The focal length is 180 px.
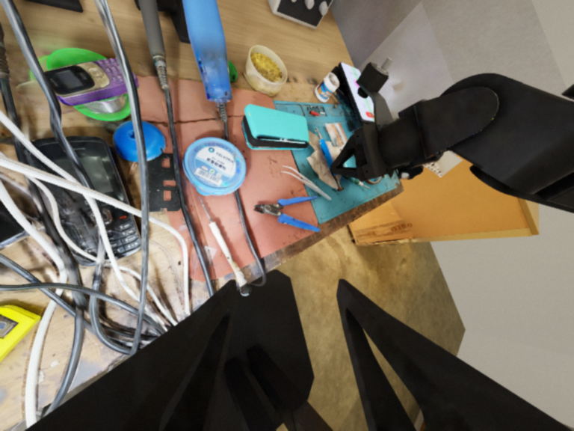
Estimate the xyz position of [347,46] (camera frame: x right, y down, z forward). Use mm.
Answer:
(168, -473, 490)

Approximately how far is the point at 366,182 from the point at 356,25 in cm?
42.5

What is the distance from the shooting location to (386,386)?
0.07 meters

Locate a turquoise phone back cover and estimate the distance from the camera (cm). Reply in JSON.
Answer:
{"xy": [264, 124], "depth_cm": 24.6}

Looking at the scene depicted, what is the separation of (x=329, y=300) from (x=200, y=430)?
4.581ft

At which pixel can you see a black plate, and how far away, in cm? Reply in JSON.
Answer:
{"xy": [155, 197], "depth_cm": 18.9}

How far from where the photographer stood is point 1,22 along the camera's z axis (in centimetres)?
16.3

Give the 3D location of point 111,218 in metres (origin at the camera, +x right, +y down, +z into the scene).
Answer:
(-0.161, 0.003, 0.162)

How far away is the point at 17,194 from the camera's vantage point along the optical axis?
14.7cm

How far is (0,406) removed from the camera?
0.12 m

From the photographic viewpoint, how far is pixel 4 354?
0.408ft

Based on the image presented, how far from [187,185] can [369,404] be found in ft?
0.77

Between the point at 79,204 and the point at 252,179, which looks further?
the point at 252,179

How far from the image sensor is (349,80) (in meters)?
0.39

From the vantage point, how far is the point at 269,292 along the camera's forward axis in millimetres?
820

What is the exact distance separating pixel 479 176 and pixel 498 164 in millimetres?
18

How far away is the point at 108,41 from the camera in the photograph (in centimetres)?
20.3

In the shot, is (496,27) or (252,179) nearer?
(252,179)

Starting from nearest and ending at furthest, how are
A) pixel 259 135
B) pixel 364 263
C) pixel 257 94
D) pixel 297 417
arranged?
1. pixel 259 135
2. pixel 257 94
3. pixel 297 417
4. pixel 364 263
